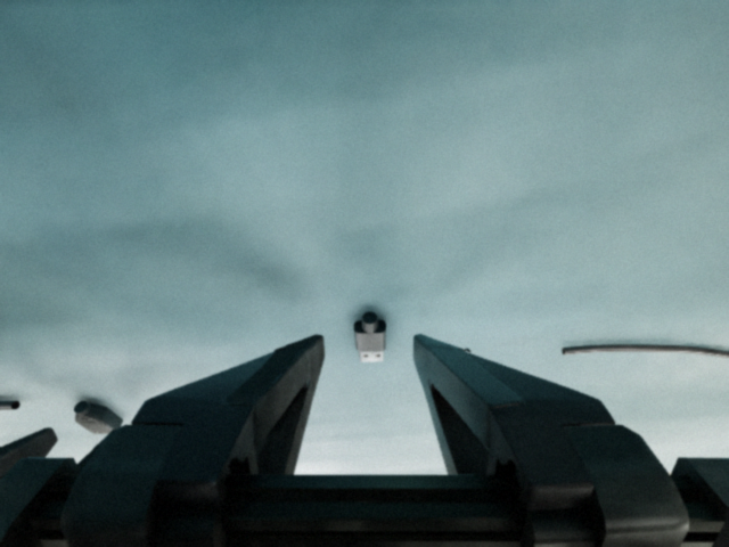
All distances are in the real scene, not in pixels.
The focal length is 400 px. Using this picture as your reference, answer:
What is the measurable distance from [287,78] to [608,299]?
152 mm

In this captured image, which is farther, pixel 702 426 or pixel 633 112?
pixel 702 426

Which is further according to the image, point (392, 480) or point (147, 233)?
point (147, 233)

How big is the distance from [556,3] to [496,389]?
8.6 centimetres

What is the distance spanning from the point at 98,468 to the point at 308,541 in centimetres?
4.2

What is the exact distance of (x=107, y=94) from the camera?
0.099m

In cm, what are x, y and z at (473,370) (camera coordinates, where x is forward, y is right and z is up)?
(11.0, 3.0, -2.7)

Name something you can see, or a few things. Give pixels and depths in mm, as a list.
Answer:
- usb plug (374, 336): 176 mm

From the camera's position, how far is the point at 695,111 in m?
0.104

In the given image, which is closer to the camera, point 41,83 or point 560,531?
point 560,531

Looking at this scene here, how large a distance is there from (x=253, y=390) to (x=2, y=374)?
0.698 feet

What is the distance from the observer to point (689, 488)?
0.080m

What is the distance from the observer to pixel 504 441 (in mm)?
80

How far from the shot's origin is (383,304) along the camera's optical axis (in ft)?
0.559

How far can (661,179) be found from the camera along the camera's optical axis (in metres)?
0.120

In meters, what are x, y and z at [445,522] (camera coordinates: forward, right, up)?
(0.075, 0.015, -0.047)

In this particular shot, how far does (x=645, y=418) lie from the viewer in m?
0.280

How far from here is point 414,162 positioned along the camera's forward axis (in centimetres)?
11.5
